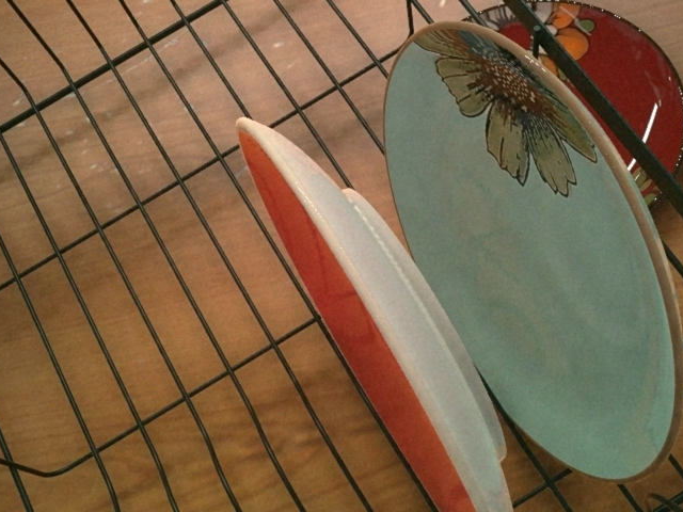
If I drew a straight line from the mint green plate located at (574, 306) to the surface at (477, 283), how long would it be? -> 0.077 m.
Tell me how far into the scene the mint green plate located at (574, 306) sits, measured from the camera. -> 0.417 m.
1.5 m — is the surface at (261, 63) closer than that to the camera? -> Yes.
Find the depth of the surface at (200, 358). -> 0.554 m.
